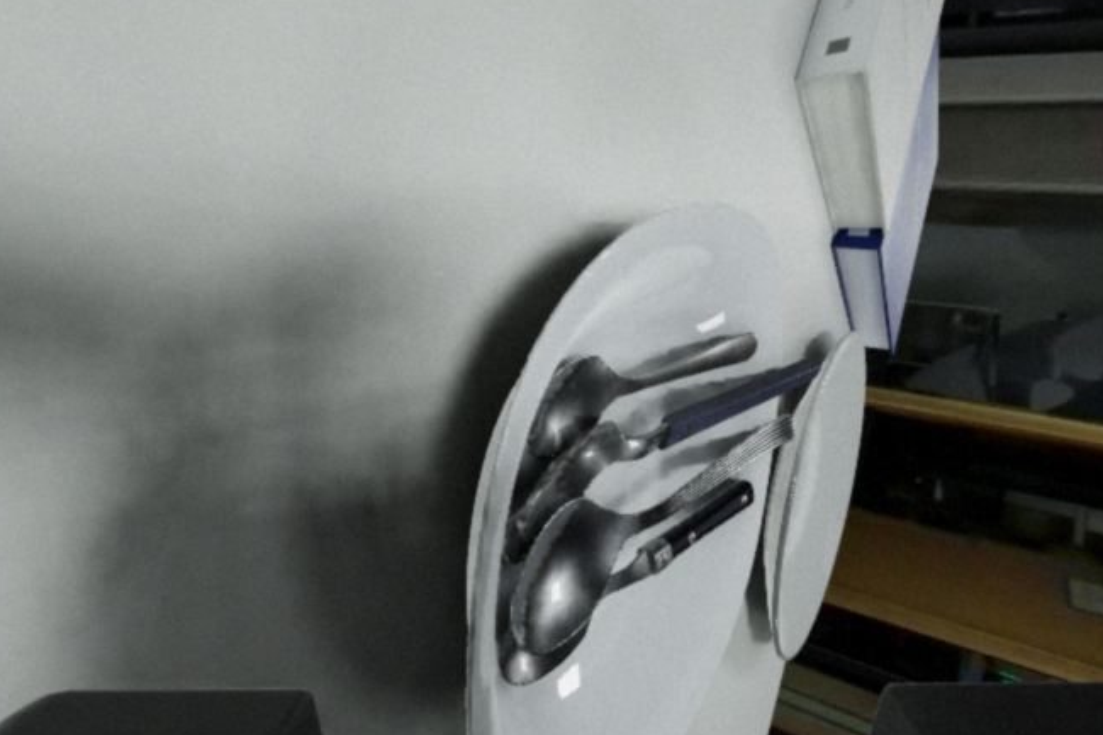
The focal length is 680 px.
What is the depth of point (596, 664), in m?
0.26
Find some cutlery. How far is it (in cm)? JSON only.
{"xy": [650, 552], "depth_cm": 25.1}
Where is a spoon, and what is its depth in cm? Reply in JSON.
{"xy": [574, 589], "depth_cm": 22.6}
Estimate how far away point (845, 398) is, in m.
0.61
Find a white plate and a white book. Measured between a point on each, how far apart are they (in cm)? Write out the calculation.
White plate: at (796, 530), depth: about 57.7 cm
White book: at (878, 60), depth: about 38.2 cm
Gap across the image: about 31.3 cm
Depth gap = 57.7 - 38.2 = 19.5 cm
Distance = sqrt(gap across the image^2 + depth gap^2) = sqrt(31.3^2 + 19.5^2) = 36.9 cm
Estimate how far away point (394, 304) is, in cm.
15.6
